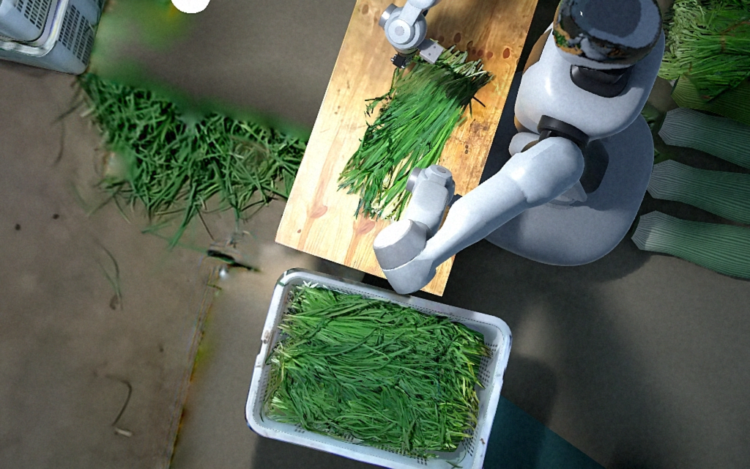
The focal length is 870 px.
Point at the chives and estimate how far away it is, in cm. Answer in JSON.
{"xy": [326, 361], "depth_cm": 250.0}
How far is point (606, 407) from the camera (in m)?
2.771
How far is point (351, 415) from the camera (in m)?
2.524
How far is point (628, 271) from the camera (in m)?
2.803
